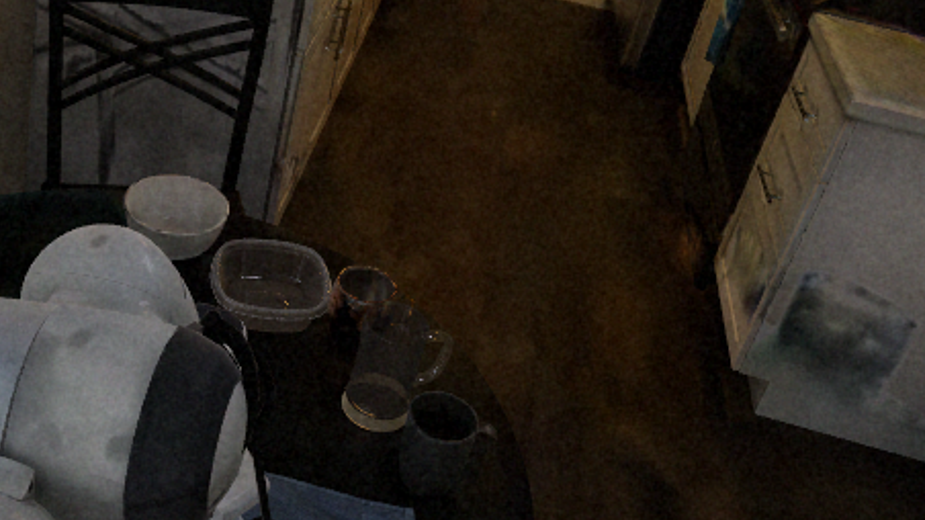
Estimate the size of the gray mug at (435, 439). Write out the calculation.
Physical span: about 12.1 cm
Opposite edges: (401, 474), (470, 405)
Apparent span = sqrt((470 - 401)^2 + (474 - 405)^2) = 98 px
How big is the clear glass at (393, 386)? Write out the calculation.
Physical span: about 16.9 cm
Opposite edges: (381, 431), (415, 307)
Apparent span = sqrt((415 - 381)^2 + (431 - 307)^2) = 129 px
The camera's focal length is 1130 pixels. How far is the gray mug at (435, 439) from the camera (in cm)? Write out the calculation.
Depth = focal length * physical span / apparent span = 1130 * 12.1 / 98 = 139.5 cm
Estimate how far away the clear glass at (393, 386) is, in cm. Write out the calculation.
Depth = focal length * physical span / apparent span = 1130 * 16.9 / 129 = 148.0 cm
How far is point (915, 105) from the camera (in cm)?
243.6
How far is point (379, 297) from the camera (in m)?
1.664
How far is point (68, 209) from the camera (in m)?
1.808
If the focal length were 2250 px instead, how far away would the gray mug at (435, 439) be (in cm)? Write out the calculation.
Depth = focal length * physical span / apparent span = 2250 * 12.1 / 98 = 277.8 cm
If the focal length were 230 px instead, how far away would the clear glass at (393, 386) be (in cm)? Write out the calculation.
Depth = focal length * physical span / apparent span = 230 * 16.9 / 129 = 30.1 cm
